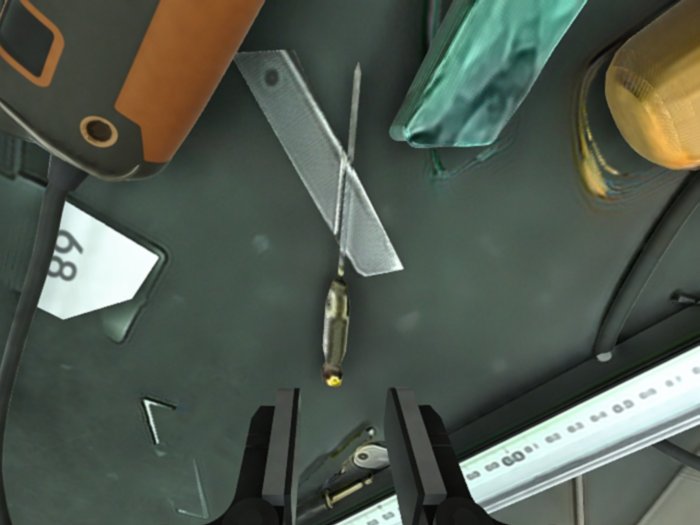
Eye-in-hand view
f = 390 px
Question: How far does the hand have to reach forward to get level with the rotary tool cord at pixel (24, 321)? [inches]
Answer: Roughly 1.3 inches

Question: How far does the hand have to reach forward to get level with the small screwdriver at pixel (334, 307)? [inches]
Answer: Roughly 1.8 inches

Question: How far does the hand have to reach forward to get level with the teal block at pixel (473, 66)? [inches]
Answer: Roughly 0.9 inches

